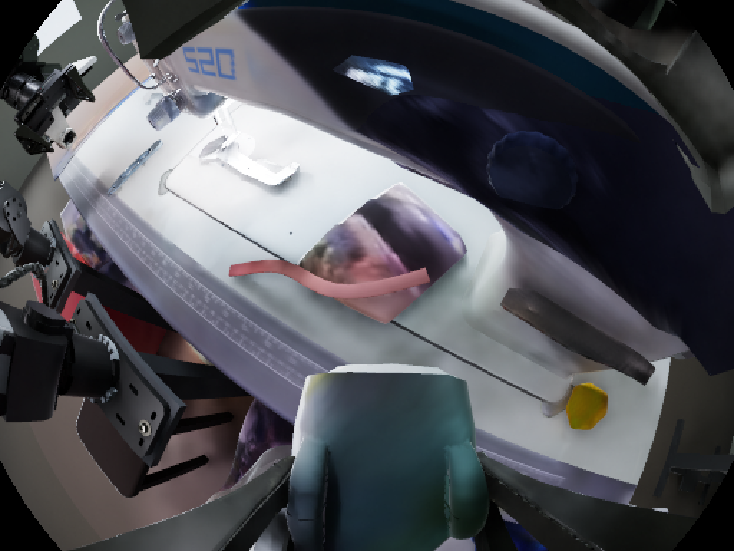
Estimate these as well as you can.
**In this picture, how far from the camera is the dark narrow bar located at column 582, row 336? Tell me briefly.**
Approximately 12.4 cm.

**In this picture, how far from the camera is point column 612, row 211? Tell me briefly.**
Approximately 6.7 cm.

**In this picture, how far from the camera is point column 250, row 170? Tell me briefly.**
Approximately 27.9 cm.

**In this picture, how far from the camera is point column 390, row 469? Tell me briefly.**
Approximately 6.8 cm.

